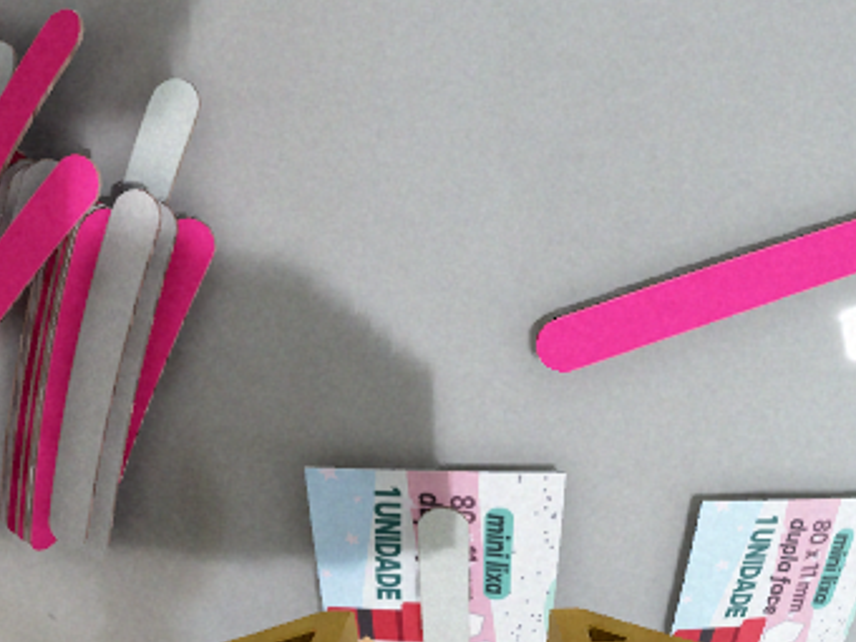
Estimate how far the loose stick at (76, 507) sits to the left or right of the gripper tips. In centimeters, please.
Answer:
left 8.0 centimetres
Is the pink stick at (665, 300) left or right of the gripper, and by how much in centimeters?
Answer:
right 3.8 centimetres
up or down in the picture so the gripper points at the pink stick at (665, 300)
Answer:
up
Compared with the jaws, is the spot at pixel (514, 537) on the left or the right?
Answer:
right
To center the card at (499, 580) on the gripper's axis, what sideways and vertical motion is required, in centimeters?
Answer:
right 0.9 centimetres and down 1.9 centimetres
